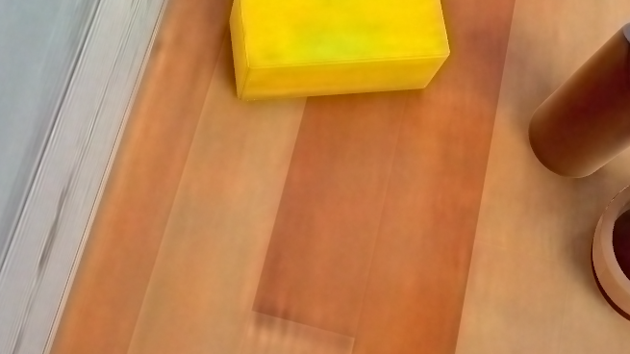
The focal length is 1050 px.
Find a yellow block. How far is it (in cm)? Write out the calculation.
Position in the image: (365, 23)
Edges: (231, 40), (445, 26)
Size in the image = √((445 − 231)² + (40 − 26)²) = 214 px
Physical size ≈ 6.3 cm
Distance = focal length × physical size / size in the image = 1050 × 6.3 / 214 = 30.9 cm
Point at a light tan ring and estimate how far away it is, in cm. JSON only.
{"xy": [615, 287], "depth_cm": 29.9}
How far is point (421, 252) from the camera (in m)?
0.312
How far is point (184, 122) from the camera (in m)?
0.313
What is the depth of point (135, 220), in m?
0.299
